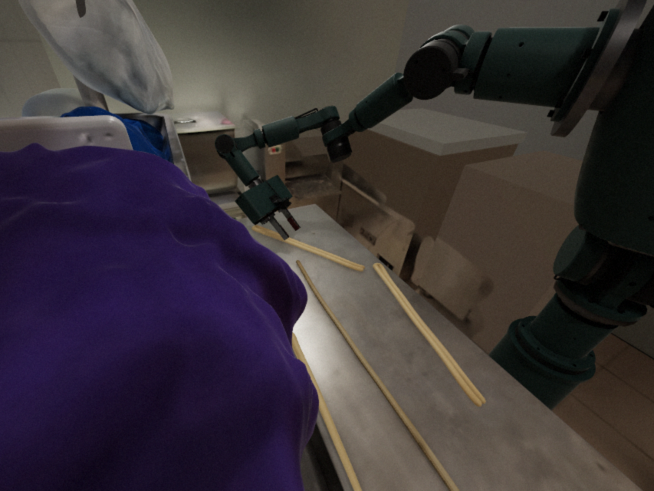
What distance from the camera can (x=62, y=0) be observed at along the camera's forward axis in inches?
7.83

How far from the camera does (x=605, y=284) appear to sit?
543 millimetres

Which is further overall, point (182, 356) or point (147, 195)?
point (147, 195)

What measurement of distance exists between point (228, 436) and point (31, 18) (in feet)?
1.185

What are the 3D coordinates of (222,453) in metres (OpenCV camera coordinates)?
(-0.026, 0.050, 0.064)

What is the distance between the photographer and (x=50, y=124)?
0.146 m

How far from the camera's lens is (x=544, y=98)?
1.379 feet

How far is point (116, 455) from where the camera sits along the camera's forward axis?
0.178 ft

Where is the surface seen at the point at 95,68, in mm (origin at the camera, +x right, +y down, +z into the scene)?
(-236, -179, 255)

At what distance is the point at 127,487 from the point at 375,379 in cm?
44.6

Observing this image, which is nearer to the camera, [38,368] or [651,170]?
[38,368]

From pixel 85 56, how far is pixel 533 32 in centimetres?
54.2

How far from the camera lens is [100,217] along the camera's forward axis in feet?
0.294

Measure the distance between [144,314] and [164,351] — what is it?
11 mm

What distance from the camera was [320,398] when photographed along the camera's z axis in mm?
416

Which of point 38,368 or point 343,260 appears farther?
point 343,260

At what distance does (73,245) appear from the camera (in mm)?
77
